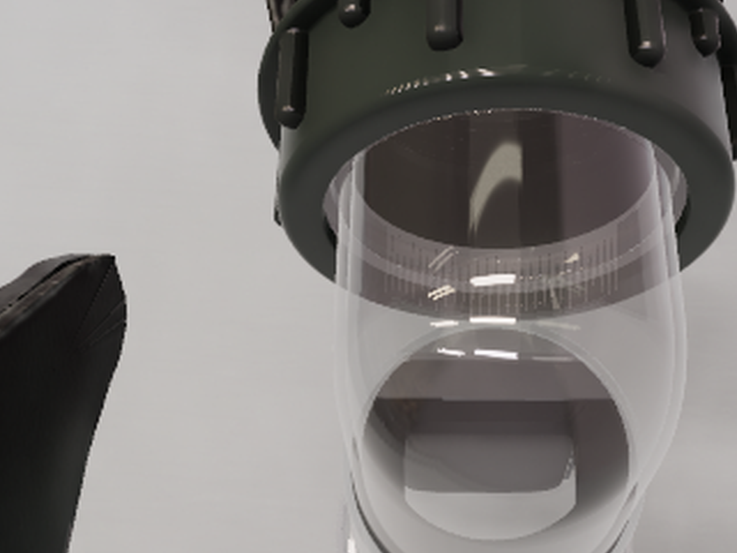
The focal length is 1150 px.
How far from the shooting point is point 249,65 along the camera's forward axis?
417mm

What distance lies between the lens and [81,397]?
0.145m

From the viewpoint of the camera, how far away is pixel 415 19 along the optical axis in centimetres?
13.5

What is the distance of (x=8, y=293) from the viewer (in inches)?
5.10

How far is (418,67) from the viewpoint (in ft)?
0.430

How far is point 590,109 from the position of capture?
132 millimetres
